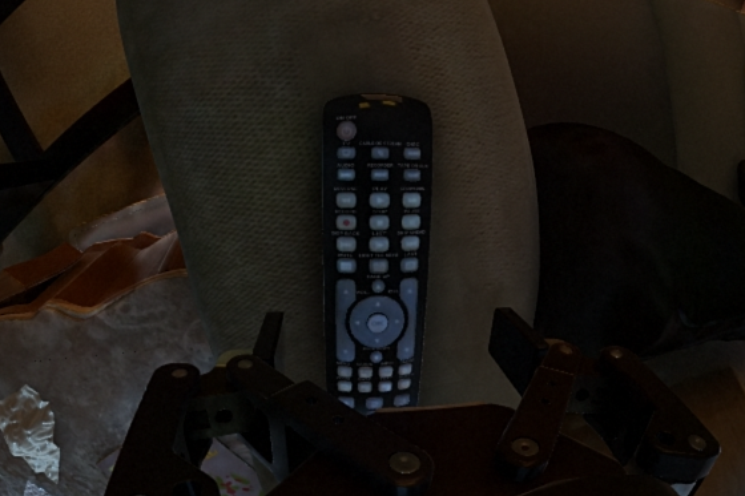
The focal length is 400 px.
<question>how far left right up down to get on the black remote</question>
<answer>That's 0.3 centimetres to the left and 2.9 centimetres up.</answer>
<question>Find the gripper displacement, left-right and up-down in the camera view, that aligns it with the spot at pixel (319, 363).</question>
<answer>I'd say 3.0 centimetres to the left and 4.3 centimetres down.</answer>
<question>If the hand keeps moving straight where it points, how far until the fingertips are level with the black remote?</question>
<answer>1.0 centimetres in the pointing direction.</answer>
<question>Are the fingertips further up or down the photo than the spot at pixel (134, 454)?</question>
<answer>In the photo, the fingertips appear further up.</answer>
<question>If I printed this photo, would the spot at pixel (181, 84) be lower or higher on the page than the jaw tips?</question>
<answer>In the photo, the spot at pixel (181, 84) appears higher than the jaw tips.</answer>
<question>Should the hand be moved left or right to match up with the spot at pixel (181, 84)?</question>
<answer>It's left for the spot at pixel (181, 84).</answer>
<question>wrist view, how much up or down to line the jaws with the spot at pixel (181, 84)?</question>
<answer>That's 10.9 centimetres up, gripper frame.</answer>
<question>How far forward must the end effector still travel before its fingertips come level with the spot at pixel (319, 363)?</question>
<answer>Something like 3.6 centimetres.</answer>
